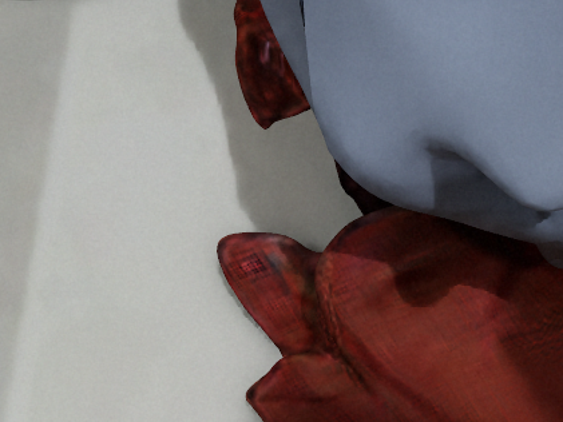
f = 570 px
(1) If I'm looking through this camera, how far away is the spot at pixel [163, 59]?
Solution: Approximately 34.6cm.
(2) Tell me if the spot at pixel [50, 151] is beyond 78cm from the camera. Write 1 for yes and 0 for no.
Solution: 0
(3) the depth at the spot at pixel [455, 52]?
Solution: About 13.2cm.
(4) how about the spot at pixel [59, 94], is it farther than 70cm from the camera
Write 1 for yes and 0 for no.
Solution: 0
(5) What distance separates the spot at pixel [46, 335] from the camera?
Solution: It's 28.0cm away.
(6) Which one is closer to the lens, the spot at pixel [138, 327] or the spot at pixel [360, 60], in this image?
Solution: It looks like the spot at pixel [360, 60] is nearer.
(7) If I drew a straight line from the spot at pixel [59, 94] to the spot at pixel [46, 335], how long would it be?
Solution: 14.4cm or so.
